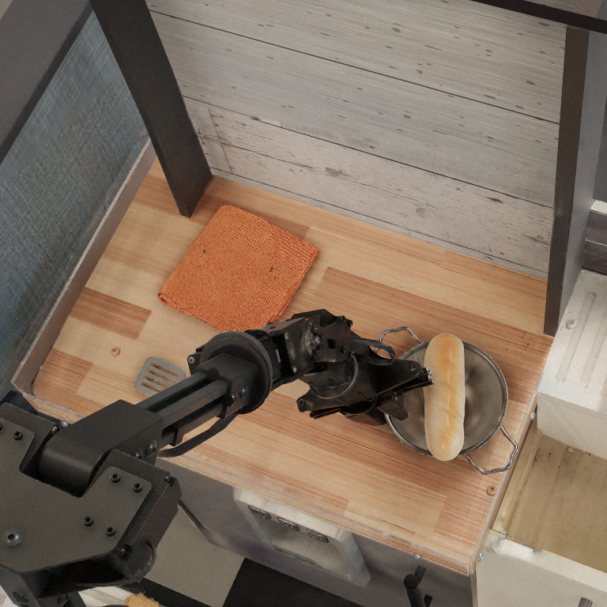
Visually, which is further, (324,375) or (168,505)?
(324,375)

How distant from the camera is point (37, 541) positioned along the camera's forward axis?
1.834 ft

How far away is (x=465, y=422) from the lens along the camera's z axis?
3.178 feet

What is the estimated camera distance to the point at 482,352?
37.75 inches

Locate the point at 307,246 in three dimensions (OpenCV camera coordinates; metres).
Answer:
(0.004, -0.048, 1.046)

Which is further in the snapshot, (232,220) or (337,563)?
(337,563)

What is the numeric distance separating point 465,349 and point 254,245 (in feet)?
0.690

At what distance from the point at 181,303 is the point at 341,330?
0.750 ft

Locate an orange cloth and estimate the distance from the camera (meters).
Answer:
(243, 277), 1.044 meters

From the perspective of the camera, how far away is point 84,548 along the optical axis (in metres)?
0.555

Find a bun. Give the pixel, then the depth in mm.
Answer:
(446, 363), 935 mm

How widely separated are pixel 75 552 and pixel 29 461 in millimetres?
56

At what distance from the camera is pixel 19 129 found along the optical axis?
3.087ft

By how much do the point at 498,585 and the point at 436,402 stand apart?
274 mm

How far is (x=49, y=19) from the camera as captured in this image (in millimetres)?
971

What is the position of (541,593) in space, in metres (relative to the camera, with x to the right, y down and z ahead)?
(0.206, 0.253, 1.073)

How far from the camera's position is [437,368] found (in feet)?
3.065

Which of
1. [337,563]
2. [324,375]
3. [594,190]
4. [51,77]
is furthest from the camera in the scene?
[594,190]

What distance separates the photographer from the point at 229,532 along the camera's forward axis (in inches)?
52.85
